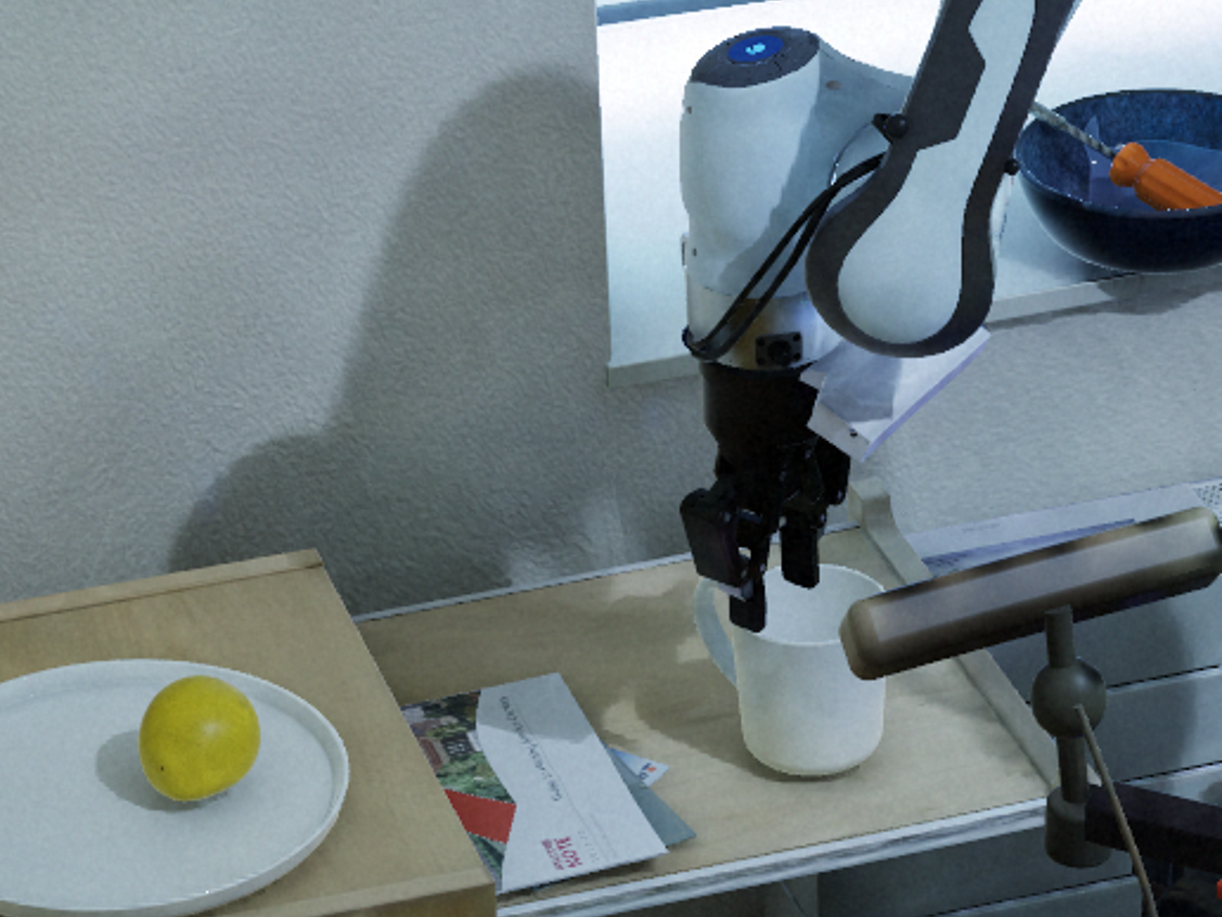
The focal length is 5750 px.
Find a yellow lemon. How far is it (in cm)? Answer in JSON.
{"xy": [190, 761], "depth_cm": 321.9}
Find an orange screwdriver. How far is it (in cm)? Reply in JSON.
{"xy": [1135, 162], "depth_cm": 369.1}
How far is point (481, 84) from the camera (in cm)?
350.7
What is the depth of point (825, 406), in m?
3.085
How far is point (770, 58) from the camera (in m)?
3.070
